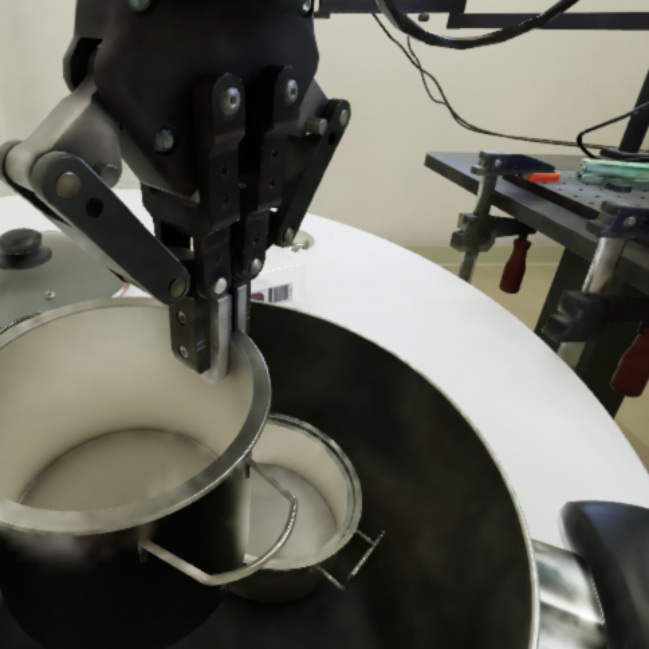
Operator: From where this photo was taken, how far away is the tall small steel pot at (75, 432) (inches)?
Robot: 7.6
Operator: What's the distance from my viewpoint to the point at (362, 270) (inches)?
Robot: 24.2
Operator: Depth of the point at (63, 368) from the viewer (inches)?
Robot: 6.8
Operator: Under 12 in from the camera, the point at (480, 232)? True or false?
Robot: false
Operator: The point at (59, 638) — depth (inches)?
Robot: 5.2
Operator: Do you think the point at (22, 103) or the point at (394, 421) is closer to the camera?
Robot: point at (394, 421)
Operator: From this vantage point, how far off is the point at (600, 191) (inches)?
Robot: 24.8
Operator: Straight-line distance, the tall small steel pot at (75, 432) to the point at (59, 638) (inches)?
Robot: 3.1
